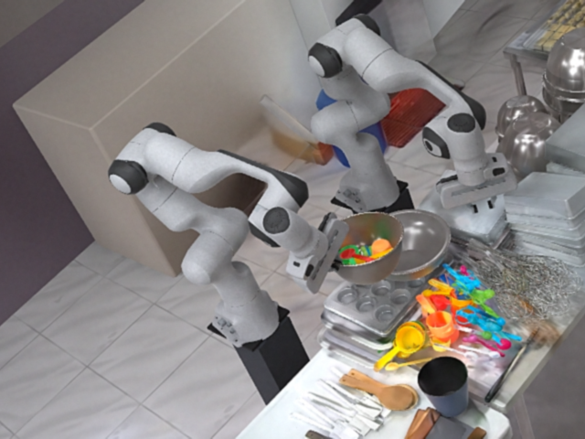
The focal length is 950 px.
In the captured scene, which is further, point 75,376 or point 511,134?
point 75,376

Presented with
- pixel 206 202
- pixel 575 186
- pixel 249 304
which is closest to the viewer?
pixel 575 186

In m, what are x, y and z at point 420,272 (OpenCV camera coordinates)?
(0.347, 0.143, 2.594)

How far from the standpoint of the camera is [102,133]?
3.85 metres

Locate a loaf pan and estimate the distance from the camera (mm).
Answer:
[570,205], 2478 mm

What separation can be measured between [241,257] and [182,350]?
548 millimetres

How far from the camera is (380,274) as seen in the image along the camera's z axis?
248.4 centimetres

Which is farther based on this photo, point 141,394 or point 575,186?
point 141,394

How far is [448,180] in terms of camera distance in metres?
2.47

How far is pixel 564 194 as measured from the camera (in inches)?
98.61

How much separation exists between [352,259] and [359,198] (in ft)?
1.79

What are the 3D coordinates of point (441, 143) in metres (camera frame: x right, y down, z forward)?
(0.375, -0.193, 2.404)

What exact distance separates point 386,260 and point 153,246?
196.4 cm

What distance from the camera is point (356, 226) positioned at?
2631mm

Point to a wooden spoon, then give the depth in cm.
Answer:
(385, 396), 247.3 cm

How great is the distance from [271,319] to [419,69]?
0.85 m

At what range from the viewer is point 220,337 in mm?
3955

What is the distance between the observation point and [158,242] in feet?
13.79

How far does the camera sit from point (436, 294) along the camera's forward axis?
260.9 cm
